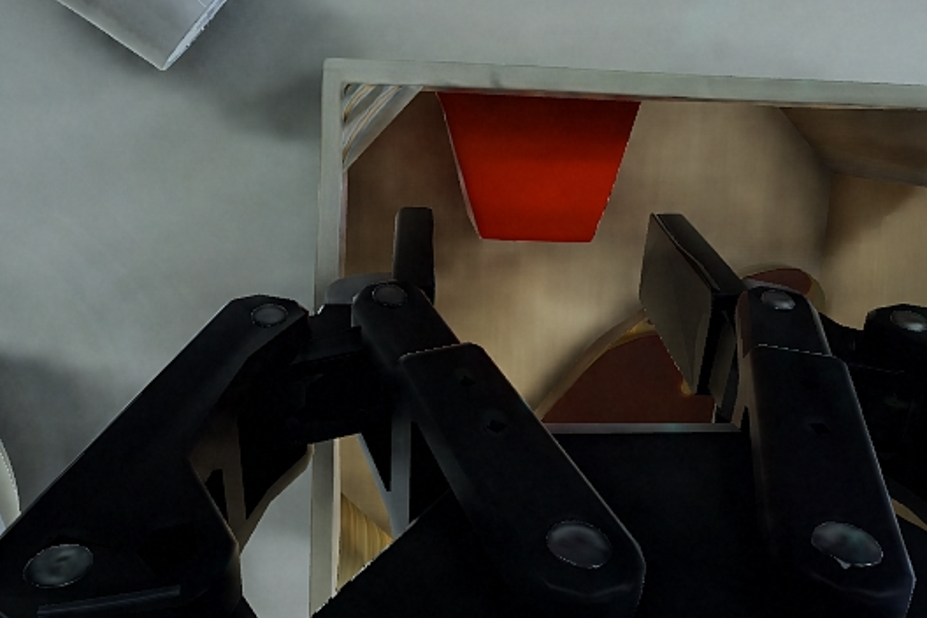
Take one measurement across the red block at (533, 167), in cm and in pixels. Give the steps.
Actual size: about 3.0 cm
Edge pixels: (530, 241), (537, 96)
Size in pixels = sqrt((537 - 530)^2 + (241 - 96)^2) = 145 px
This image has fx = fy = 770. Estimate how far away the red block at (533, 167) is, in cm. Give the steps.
Distance from the camera = focal length * actual size / size in pixels = 770 * 3.0 / 145 = 15.9 cm
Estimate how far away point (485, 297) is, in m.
0.201
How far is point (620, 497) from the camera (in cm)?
8.6
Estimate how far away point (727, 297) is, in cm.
13.2
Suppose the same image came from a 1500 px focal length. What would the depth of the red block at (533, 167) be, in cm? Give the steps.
Distance from the camera = focal length * actual size / size in pixels = 1500 * 3.0 / 145 = 31.0 cm
